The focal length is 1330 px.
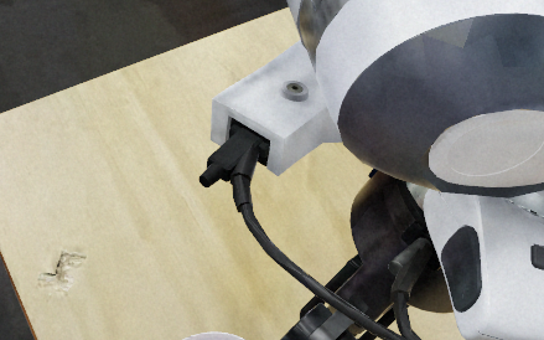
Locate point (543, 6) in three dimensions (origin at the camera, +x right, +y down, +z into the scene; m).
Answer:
(0.085, -0.051, 0.427)

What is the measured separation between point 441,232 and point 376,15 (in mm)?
141

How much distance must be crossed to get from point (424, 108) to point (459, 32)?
1.06 inches

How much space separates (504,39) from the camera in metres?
0.421

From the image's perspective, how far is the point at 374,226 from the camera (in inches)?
23.43

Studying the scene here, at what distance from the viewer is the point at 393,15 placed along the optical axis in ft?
1.407

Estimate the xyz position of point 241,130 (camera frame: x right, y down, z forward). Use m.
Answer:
(-0.013, -0.016, 0.552)

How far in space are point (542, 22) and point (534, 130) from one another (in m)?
0.039

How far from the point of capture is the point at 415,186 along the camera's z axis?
0.560 metres

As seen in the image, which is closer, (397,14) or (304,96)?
(397,14)

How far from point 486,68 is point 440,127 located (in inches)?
0.95

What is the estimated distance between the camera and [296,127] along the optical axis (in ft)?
1.798

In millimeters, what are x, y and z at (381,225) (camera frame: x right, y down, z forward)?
(48, 24, 591)

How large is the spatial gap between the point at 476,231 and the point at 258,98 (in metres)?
0.106

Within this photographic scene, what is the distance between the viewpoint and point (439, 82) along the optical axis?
0.425 metres

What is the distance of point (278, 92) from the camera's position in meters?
0.565

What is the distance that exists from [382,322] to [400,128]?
0.704ft

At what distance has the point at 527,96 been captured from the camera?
0.427 m

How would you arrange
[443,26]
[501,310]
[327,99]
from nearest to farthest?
[443,26] < [327,99] < [501,310]

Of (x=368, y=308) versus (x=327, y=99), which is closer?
(x=327, y=99)

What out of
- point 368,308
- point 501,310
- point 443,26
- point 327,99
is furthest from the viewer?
point 368,308

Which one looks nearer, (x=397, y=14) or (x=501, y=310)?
(x=397, y=14)

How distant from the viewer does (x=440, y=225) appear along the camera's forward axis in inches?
21.54
